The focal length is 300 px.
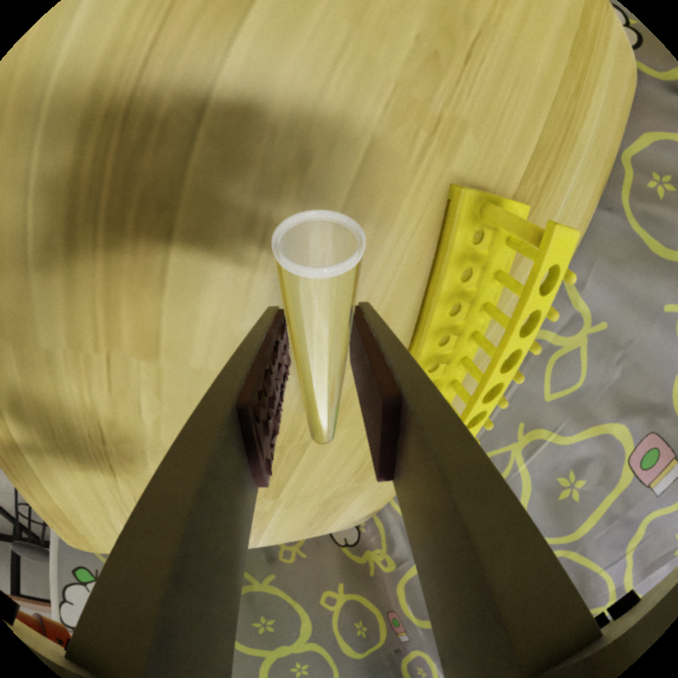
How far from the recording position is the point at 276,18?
81 mm

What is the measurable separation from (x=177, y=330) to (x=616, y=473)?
18.52 inches

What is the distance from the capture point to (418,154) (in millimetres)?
154

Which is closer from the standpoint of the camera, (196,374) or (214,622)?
(214,622)

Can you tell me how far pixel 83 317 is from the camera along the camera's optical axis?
0.132m

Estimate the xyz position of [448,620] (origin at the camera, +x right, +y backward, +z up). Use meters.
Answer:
(0.012, -0.021, -0.030)

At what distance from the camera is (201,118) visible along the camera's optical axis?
0.103 meters

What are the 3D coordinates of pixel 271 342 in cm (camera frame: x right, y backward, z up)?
(-1.5, -6.6, -0.1)

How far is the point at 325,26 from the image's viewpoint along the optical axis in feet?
0.297

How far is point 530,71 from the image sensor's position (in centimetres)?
13.0

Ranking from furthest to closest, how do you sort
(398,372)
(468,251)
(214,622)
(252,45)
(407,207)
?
(468,251), (407,207), (252,45), (398,372), (214,622)

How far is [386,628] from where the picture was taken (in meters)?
0.379

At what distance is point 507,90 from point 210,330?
0.263m

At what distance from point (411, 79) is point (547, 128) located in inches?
5.68

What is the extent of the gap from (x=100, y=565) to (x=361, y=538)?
52.2 centimetres

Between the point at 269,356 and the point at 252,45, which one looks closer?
the point at 269,356

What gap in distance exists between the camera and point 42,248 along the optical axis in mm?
99
